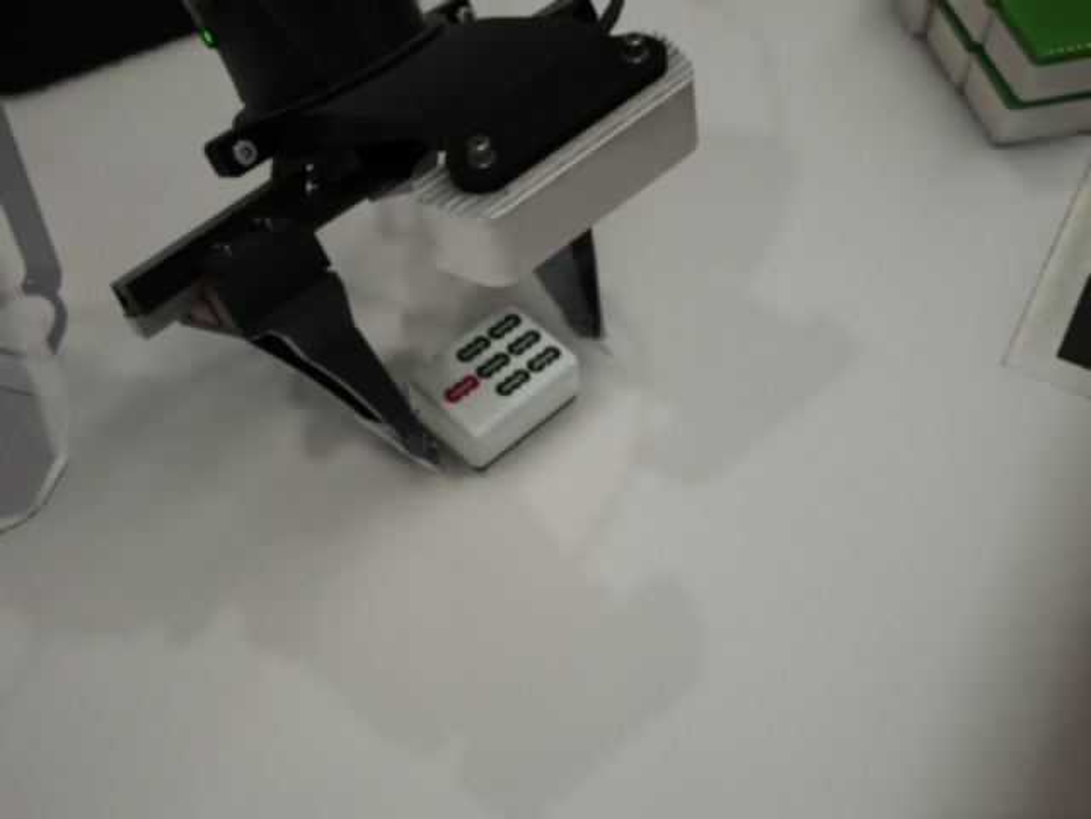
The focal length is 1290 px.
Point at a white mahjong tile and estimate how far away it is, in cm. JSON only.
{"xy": [496, 372], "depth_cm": 39.5}
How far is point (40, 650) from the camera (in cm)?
36.7
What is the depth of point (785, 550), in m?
0.38
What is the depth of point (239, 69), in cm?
33.8
